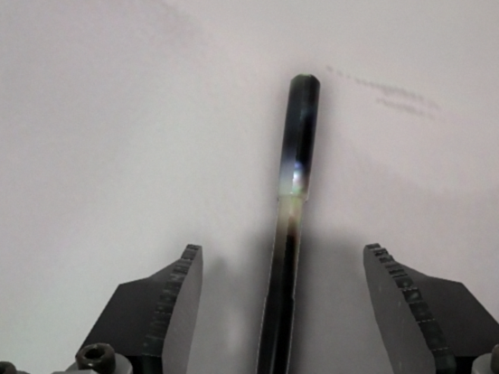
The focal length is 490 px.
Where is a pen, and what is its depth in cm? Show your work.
Pixel: (277, 350)
Opposite edges: (263, 313), (293, 317)
Size in pixels = √((293 - 263)² + (317 - 313)²) = 30 px
Real size ≈ 1.1 cm
Distance from the camera = focal length · real size / size in pixels = 490 · 1.1 / 30 = 18.0 cm
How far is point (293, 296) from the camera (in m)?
0.183
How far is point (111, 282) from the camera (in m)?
0.203
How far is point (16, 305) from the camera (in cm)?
20.7
